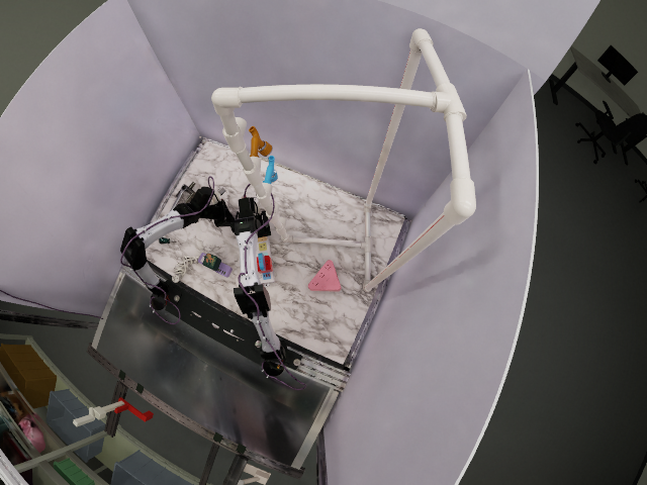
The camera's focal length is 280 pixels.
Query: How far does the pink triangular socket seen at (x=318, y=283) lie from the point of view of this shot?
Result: 45.7 inches
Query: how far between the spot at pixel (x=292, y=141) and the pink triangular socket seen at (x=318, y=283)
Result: 23.5 inches
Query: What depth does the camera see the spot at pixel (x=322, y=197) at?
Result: 51.2 inches
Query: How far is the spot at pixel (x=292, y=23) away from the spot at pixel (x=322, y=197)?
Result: 32.2 inches
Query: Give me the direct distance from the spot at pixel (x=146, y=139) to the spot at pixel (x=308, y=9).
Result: 36.5 inches
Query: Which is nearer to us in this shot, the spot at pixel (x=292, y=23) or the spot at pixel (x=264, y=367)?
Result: the spot at pixel (x=292, y=23)
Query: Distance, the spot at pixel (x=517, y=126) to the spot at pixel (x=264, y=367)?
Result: 46.8 inches
